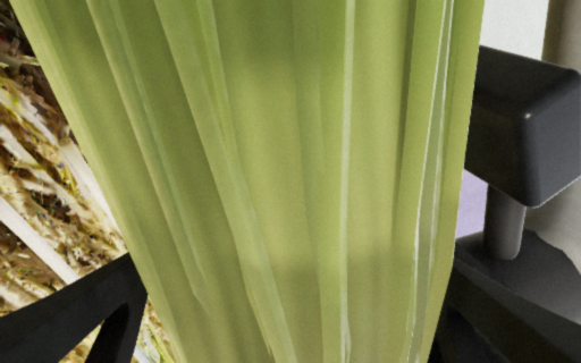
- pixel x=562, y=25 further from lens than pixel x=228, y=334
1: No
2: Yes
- 2
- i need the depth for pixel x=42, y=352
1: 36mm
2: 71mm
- 2
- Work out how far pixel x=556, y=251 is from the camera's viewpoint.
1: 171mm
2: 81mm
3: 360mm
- 1
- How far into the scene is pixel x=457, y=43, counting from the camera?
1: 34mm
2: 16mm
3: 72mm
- 3
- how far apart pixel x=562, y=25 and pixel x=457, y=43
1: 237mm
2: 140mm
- 1
